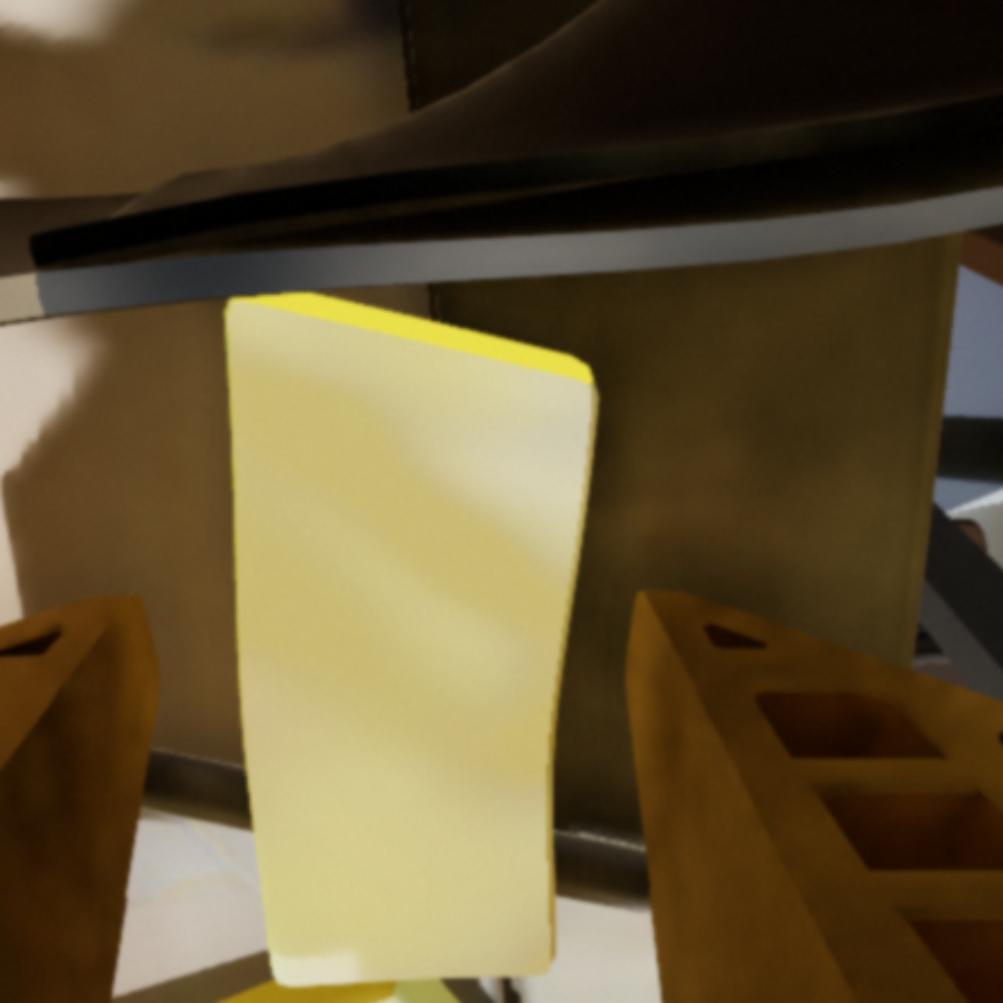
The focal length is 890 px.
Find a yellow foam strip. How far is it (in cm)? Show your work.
Position in the image: (426, 669)
Edge pixels: (238, 642), (568, 629)
Apparent size = √((568 - 238)² + (642 - 629)²) = 330 px
True size ≈ 3.1 cm
Depth = focal length × true size / apparent size = 890 × 3.1 / 330 = 8.4 cm
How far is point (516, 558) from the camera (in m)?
0.08
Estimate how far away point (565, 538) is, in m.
0.08
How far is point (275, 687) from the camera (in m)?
0.09
